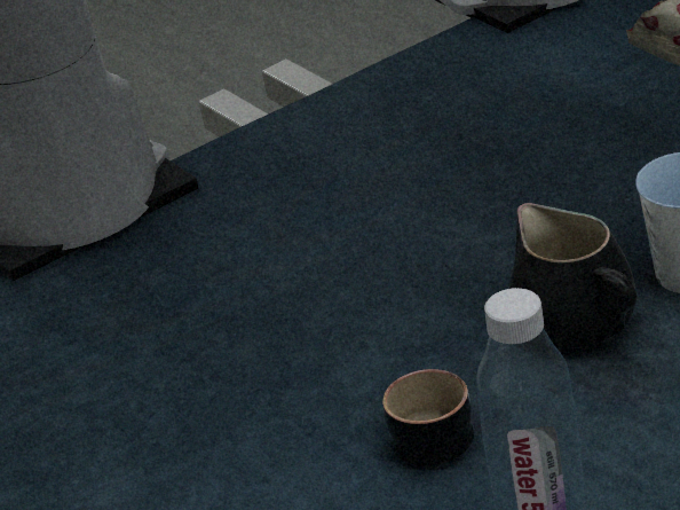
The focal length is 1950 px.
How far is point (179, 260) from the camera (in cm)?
149.7
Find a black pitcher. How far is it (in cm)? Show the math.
Pixel: (587, 268)
Opposite edges: (566, 348), (582, 213)
Apparent size = √((582 - 566)² + (348 - 213)²) = 136 px
True size ≈ 9.7 cm
Depth = focal length × true size / apparent size = 1950 × 9.7 / 136 = 139.1 cm
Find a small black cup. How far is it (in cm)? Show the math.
Pixel: (422, 412)
Opposite edges: (421, 370), (435, 465)
Apparent size = √((435 - 421)² + (465 - 370)²) = 96 px
True size ≈ 6.7 cm
Depth = focal length × true size / apparent size = 1950 × 6.7 / 96 = 136.1 cm
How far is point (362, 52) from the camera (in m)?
3.278
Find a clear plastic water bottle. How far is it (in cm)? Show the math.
Pixel: (523, 477)
Opposite edges: (490, 480), (581, 468)
Apparent size = √((581 - 490)² + (480 - 468)²) = 92 px
True size ≈ 5.3 cm
Depth = focal length × true size / apparent size = 1950 × 5.3 / 92 = 112.3 cm
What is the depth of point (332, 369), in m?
1.373
